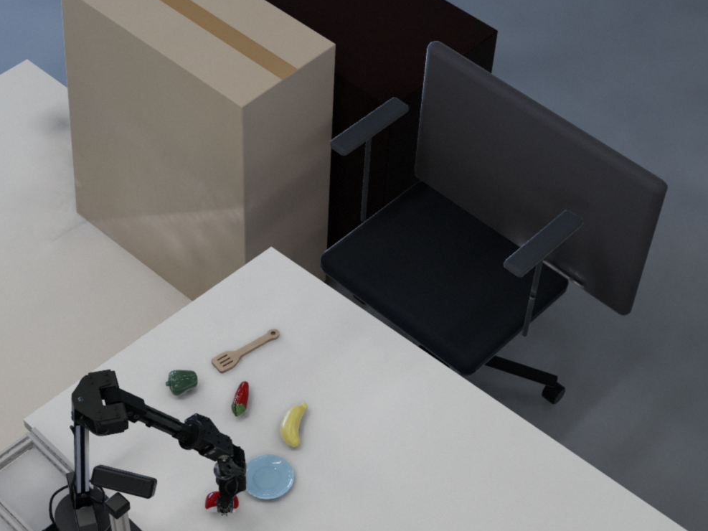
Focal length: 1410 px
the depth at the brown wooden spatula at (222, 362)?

8.8ft

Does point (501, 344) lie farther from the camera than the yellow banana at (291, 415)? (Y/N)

Y

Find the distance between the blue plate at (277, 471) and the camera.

8.3ft

